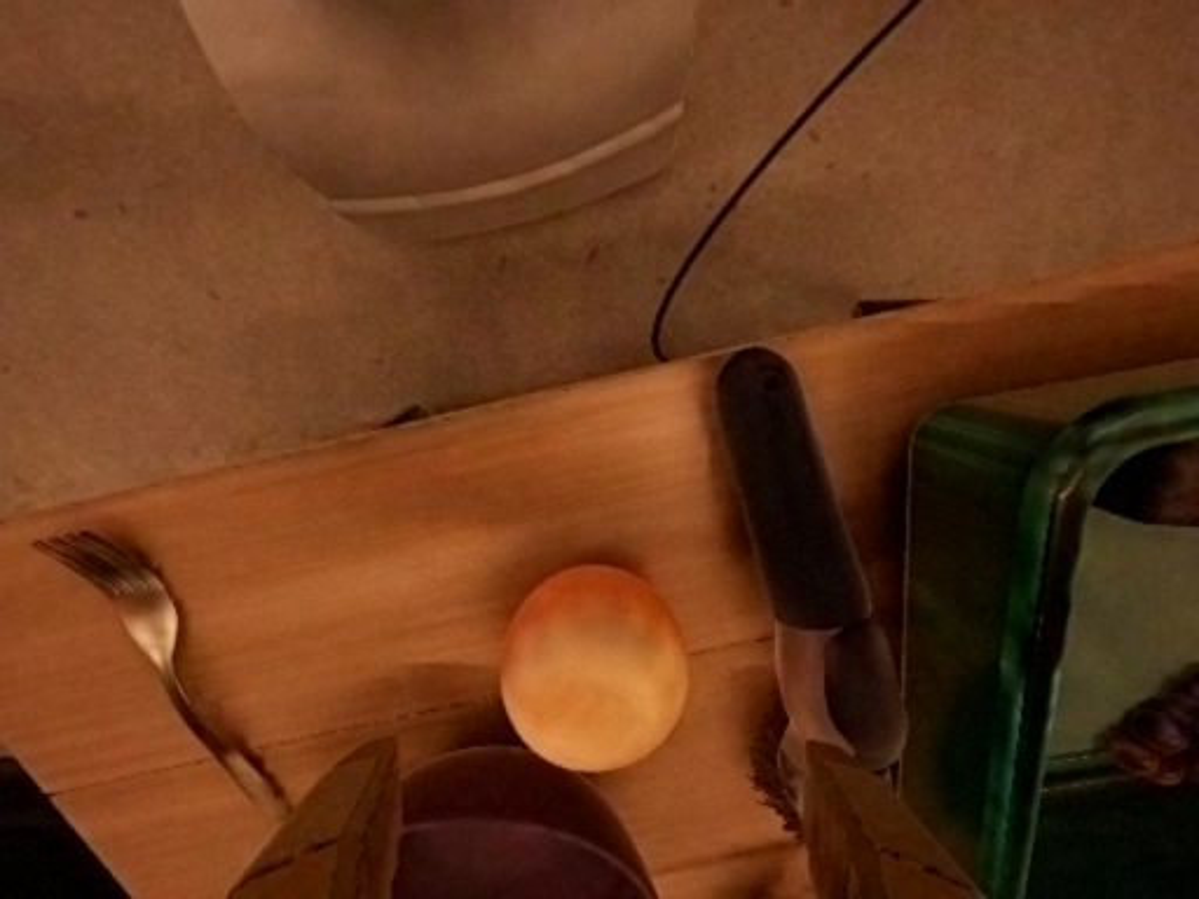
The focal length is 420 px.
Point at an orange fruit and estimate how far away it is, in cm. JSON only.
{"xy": [588, 698], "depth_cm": 14.4}
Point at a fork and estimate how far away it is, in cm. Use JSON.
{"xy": [158, 626], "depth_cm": 18.9}
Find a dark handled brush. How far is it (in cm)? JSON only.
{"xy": [811, 626], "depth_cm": 15.2}
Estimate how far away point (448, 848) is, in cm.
22.6
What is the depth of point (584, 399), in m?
0.173
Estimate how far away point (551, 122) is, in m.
0.349
